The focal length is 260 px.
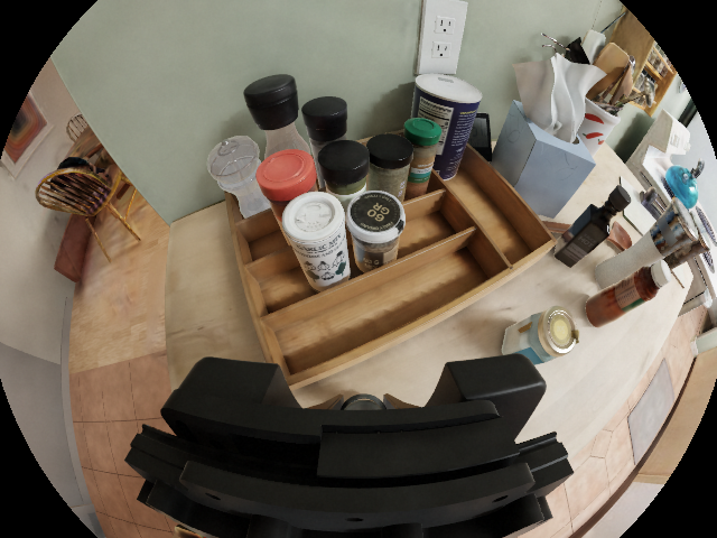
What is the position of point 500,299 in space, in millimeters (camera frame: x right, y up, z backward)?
(176, -38, -286)

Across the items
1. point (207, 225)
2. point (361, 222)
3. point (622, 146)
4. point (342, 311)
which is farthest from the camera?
point (622, 146)

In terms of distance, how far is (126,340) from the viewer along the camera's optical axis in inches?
44.99

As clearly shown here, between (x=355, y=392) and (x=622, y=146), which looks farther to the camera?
(x=622, y=146)

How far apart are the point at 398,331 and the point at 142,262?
6.444ft

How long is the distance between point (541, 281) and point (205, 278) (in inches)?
18.10

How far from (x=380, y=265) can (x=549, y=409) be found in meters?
0.276

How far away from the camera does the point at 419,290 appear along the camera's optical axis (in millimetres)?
285

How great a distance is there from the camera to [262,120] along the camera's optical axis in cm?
20.7

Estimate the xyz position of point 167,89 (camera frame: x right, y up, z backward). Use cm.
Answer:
(-22.1, 20.8, -18.8)

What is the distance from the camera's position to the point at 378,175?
257 millimetres

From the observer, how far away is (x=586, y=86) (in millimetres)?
183

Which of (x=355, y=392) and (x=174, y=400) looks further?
(x=355, y=392)

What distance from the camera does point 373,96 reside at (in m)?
0.306

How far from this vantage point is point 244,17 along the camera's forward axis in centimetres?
15.8

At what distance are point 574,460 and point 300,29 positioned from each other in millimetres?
1922

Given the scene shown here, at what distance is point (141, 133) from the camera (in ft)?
0.708
